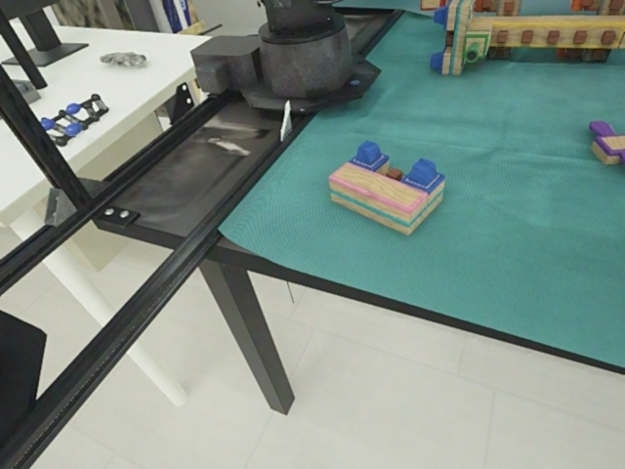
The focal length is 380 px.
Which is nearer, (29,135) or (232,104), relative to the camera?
(29,135)

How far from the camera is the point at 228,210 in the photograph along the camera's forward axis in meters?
0.394

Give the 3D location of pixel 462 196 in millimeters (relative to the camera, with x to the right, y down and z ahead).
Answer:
(153, -38, 392)

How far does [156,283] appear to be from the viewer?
0.341 meters

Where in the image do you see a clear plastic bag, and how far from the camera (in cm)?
[122, 57], 86.9 cm

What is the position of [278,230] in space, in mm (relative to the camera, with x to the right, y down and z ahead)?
(-34, -4, 391)

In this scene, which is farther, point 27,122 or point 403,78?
point 403,78

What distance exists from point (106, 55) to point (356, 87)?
686 millimetres

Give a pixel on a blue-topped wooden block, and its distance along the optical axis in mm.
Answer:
(369, 152), 389 mm

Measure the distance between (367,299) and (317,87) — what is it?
12.92 inches

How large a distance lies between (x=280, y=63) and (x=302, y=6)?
76 mm

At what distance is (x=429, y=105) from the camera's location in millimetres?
536

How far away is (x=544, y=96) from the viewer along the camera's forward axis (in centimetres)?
51.4

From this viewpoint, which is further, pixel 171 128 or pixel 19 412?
pixel 171 128

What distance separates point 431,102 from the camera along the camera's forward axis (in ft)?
1.777

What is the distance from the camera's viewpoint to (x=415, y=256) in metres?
0.343

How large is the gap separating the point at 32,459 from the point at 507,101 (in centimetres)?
61.4

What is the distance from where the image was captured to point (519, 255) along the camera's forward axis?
0.329m

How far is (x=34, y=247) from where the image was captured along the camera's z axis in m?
0.394

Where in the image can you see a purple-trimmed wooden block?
(604, 150)
